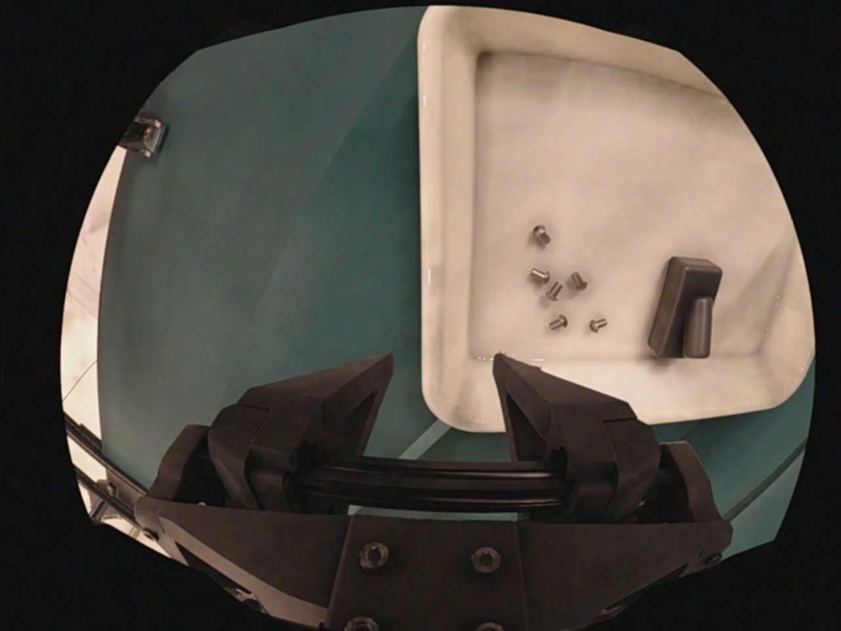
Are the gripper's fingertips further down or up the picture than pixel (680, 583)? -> up
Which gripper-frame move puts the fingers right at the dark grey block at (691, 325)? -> 145 mm to the right, 11 mm up, 24 mm forward
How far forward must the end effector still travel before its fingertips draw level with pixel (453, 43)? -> 24 mm
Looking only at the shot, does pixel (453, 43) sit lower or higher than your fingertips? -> higher
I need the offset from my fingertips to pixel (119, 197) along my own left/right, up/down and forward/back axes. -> 226 mm to the left, 83 mm up, 56 mm forward
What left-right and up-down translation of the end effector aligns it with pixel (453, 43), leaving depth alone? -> 2 mm to the right, 139 mm up
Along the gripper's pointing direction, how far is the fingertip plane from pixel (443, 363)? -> 15 mm
